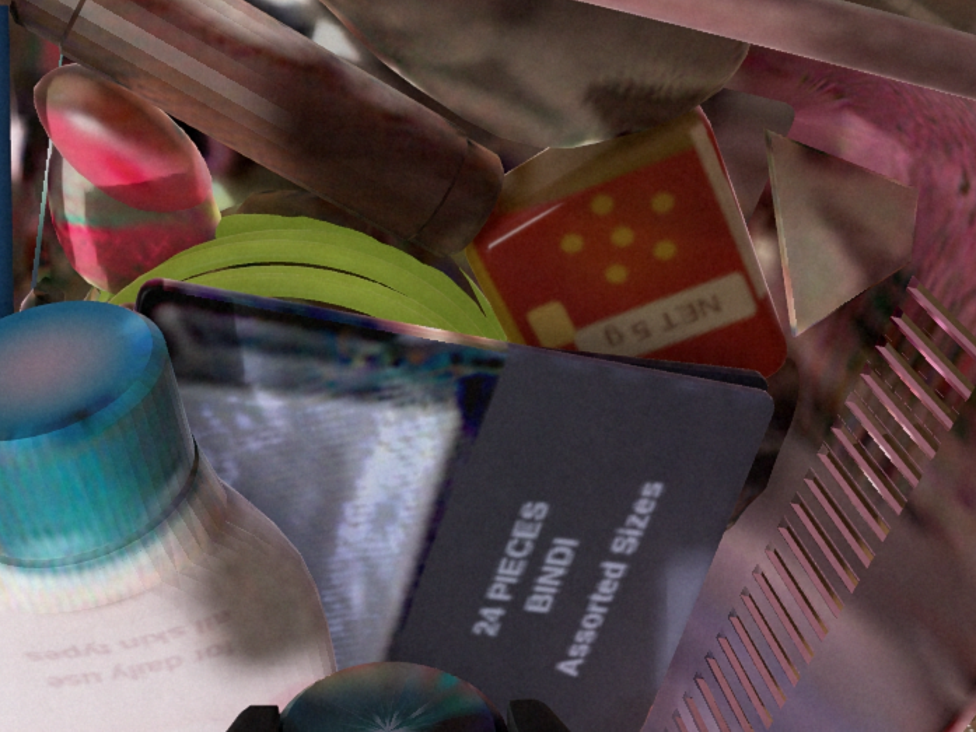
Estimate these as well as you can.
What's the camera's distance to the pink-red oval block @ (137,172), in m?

Roughly 0.165 metres from the viewpoint.

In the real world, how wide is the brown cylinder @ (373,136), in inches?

Around 0.6 inches, I'd say.

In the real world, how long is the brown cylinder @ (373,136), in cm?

It's 3.9 centimetres long.

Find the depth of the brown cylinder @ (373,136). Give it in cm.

The brown cylinder @ (373,136) sits about 15.7 centimetres away.

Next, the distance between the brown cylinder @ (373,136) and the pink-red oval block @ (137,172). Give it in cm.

Best guess: 3.2 centimetres.

